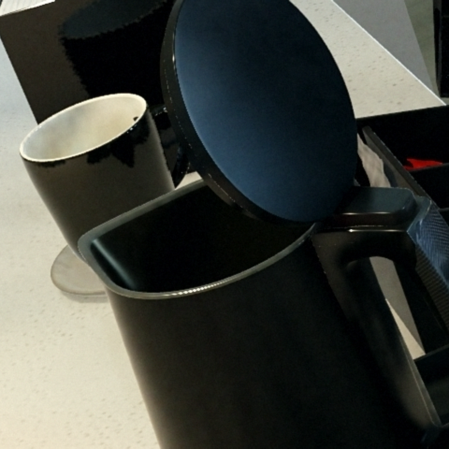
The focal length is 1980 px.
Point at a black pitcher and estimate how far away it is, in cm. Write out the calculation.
Location: (258, 260)
Edges: (113, 311), (410, 190)
Size in the image = √((410 − 113)² + (311 − 190)²) = 321 px
Physical size ≈ 14.4 cm
Depth = focal length × physical size / size in the image = 1980 × 14.4 / 321 = 88.8 cm
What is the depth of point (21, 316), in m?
1.31
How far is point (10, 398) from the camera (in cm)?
121.1
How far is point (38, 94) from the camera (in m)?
1.39
